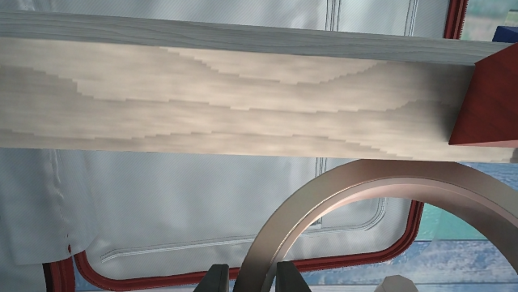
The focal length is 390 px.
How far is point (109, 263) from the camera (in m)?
0.470
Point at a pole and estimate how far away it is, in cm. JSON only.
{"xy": [142, 70], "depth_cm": 5.8}
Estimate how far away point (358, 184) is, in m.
0.101
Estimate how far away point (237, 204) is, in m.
0.473
